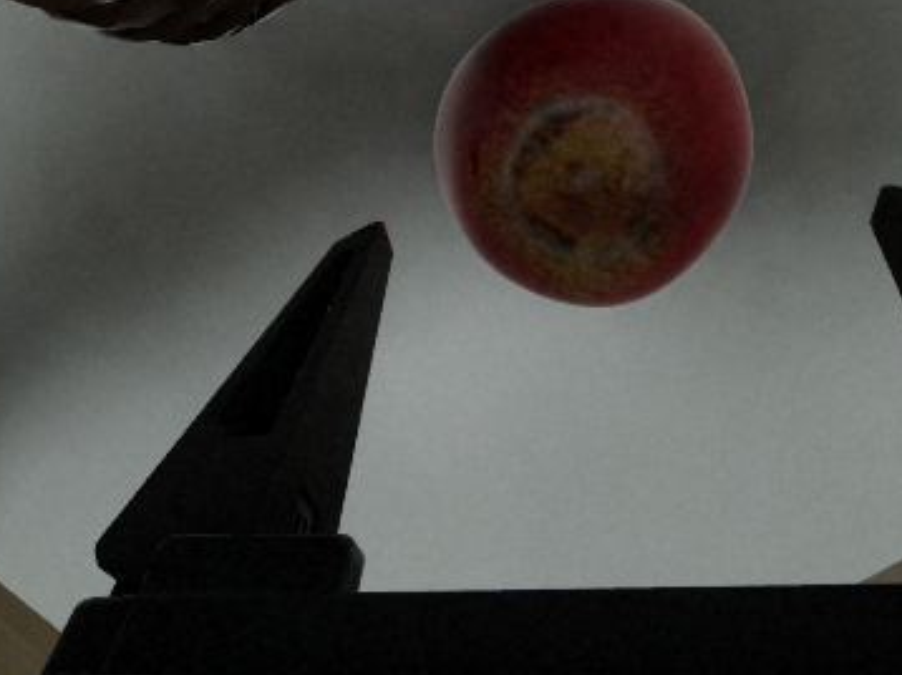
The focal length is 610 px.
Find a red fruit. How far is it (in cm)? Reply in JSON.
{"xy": [646, 109], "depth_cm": 12.0}
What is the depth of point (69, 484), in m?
0.243
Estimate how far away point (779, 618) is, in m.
0.049
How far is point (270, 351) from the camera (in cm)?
9.1
